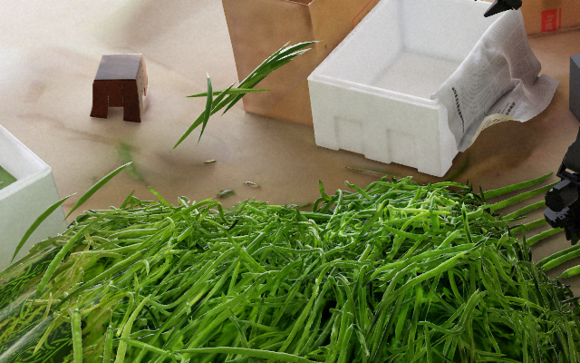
The estimated distance from the white newspaper sheet seen at [507, 62] to the long green vegetable seen at [76, 318] is 1.54 metres.
The estimated distance from the green chilli seen at [530, 182] to the brown stool seen at [126, 75] is 1.27 metres.
The estimated distance from the spot at [434, 359] to the spot at [551, 6] is 1.80 metres.
The estimated distance from the spot at [429, 289] to the spot at [438, 57] is 1.44 metres.
The estimated distance from the spot at [256, 284] to the spot at [186, 133] is 0.36 metres.
